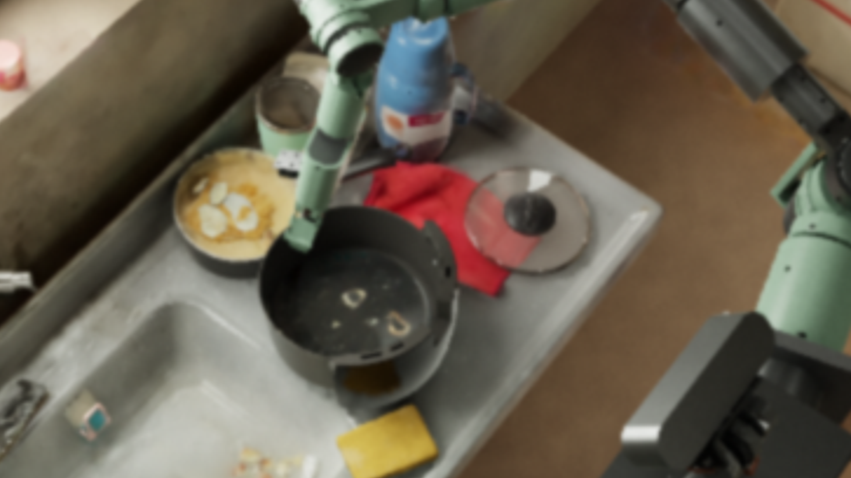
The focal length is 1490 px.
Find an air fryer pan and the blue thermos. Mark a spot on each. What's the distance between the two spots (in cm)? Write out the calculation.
Air fryer pan: at (380, 319), depth ≈ 192.9 cm
Blue thermos: at (411, 125), depth ≈ 196.4 cm
Offset across the image ≈ 26.2 cm
Depth offset = 196.4 − 192.9 = 3.5 cm
Total distance = √(offset across the image² + depth offset²) = √(26.2² + 3.5²) = 26.4 cm
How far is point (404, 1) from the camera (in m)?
1.496
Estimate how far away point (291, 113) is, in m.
1.990
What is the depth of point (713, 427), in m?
1.138
